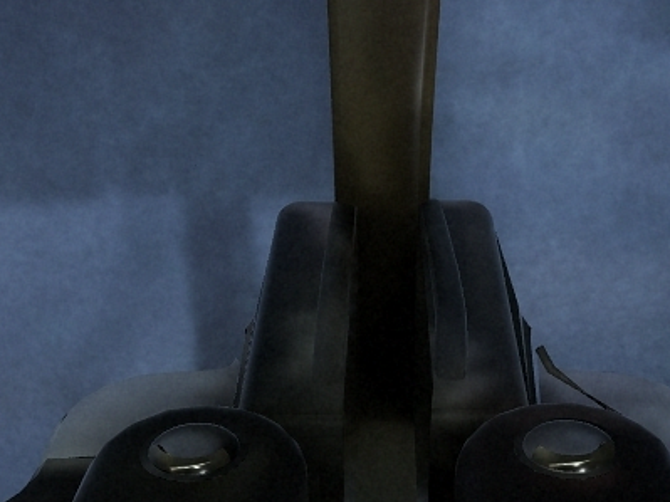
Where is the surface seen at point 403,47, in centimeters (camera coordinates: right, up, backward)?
(0.6, 1.7, -9.8)

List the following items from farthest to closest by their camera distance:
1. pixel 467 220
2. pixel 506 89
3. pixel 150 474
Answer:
1. pixel 506 89
2. pixel 467 220
3. pixel 150 474

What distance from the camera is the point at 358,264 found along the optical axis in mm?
106

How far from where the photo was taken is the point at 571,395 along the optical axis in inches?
3.11

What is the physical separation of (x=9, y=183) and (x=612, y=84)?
80 mm

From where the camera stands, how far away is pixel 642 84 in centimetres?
14.7

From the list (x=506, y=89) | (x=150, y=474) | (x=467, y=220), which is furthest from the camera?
(x=506, y=89)

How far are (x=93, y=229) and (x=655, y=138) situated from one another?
7.6 cm

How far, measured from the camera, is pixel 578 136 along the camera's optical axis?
0.15 meters

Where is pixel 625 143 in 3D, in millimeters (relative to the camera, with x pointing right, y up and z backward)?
(37, 14, -152)

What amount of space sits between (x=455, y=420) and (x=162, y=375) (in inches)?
0.86

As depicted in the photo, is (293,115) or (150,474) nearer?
(150,474)

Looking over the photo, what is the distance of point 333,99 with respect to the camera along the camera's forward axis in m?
0.10

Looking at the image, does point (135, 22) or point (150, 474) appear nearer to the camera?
point (150, 474)

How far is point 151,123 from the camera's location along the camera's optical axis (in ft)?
0.51

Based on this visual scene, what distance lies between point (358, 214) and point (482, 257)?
1.5 cm

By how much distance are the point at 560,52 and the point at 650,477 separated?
0.304 ft

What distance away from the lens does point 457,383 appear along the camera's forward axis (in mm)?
75

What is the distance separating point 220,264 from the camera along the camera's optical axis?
16.1cm

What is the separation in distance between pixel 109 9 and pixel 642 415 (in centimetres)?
9.9

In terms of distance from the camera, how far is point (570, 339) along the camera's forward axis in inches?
6.54

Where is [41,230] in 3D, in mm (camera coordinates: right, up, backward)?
(-40, 3, -166)

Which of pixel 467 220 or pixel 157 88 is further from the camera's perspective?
pixel 157 88
